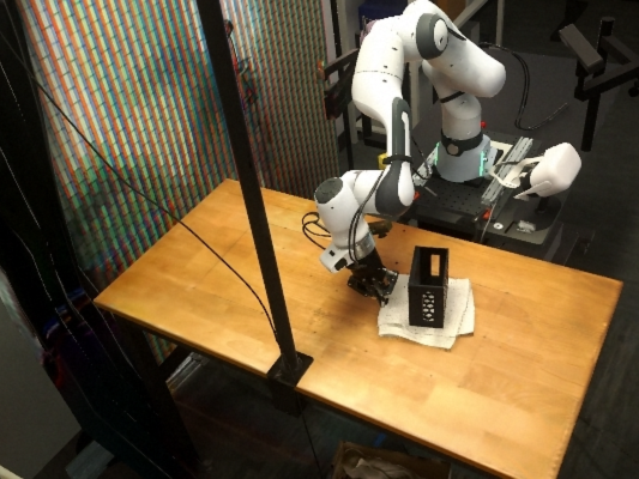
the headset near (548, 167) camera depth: 1.7 meters
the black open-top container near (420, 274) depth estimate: 1.6 meters
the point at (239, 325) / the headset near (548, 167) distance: 0.9 meters
